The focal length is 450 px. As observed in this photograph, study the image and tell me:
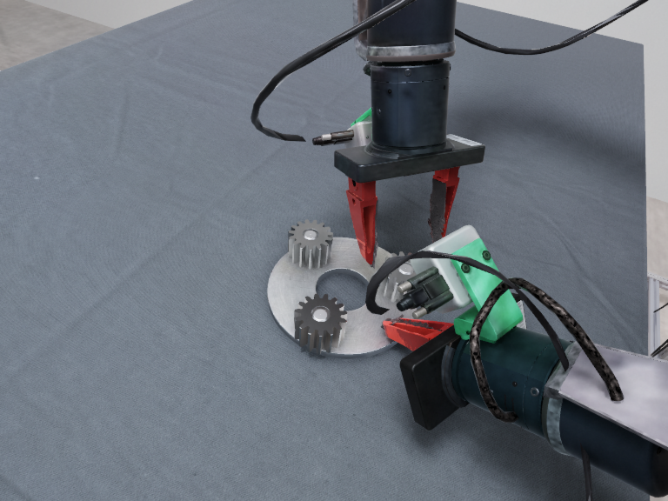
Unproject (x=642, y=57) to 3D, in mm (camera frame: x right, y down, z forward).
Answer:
(635, -397, 930)

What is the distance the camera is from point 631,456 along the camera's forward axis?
201 mm

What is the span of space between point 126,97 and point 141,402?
47.8cm

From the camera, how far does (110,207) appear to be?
0.476m

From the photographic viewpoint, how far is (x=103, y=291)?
39.7 centimetres

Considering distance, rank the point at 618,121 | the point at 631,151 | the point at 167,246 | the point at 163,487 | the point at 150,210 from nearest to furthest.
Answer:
the point at 163,487
the point at 167,246
the point at 150,210
the point at 631,151
the point at 618,121

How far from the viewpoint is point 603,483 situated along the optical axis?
315 millimetres

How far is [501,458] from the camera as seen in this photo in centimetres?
32.2

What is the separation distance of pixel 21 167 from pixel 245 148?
25.2 cm

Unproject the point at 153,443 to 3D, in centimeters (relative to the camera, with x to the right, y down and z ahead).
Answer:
(-12.4, 13.2, 31.0)

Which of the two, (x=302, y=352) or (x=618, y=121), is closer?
(x=302, y=352)

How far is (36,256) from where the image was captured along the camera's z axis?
0.420m

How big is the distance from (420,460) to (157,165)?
426 mm

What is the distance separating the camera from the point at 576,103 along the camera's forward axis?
0.748 meters

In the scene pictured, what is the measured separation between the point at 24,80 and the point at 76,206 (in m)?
0.322

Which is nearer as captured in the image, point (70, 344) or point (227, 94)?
point (70, 344)

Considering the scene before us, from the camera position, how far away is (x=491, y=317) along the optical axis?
0.264m
